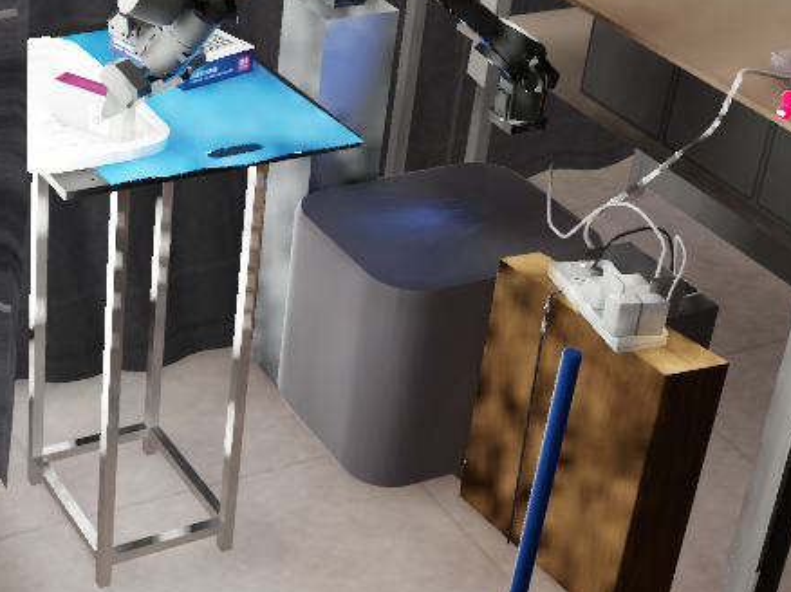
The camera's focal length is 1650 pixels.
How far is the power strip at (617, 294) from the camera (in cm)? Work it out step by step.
Physical size ≈ 10.3 cm
Opposite edges: (587, 321), (640, 274)
Size in the image = √((640 - 587)² + (321 - 274)²) = 71 px
Depth = focal length · physical size / size in the image = 1650 · 10.3 / 71 = 239.4 cm
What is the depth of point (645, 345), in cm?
237.8
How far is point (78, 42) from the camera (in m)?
2.53
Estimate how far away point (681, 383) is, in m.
2.35
